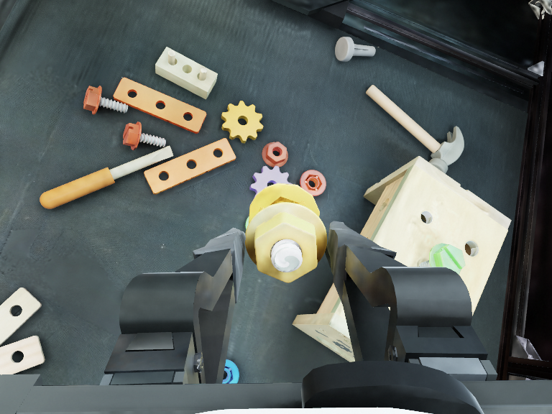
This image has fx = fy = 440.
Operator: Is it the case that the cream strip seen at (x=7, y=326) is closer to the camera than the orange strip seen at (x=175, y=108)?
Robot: yes
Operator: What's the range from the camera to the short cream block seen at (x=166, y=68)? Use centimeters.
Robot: 54.4 cm
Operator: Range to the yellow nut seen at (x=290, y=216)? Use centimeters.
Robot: 17.7 cm
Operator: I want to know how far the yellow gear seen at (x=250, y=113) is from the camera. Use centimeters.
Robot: 57.0 cm
